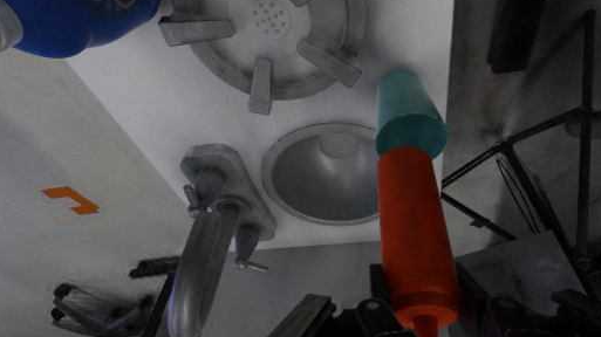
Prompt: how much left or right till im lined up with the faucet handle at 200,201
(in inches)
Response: 6.7 in left or so.

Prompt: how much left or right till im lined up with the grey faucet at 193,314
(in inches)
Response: 5.4 in left or so.

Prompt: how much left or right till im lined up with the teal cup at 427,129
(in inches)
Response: 1.0 in right or so.

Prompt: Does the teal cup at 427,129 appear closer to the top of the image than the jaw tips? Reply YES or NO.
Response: YES.

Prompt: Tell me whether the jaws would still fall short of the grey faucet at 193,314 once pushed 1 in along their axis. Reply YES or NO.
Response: YES

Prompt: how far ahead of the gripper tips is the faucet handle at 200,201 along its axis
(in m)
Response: 0.126 m in the pointing direction.

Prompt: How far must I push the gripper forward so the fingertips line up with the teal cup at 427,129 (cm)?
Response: Roughly 8.9 cm.

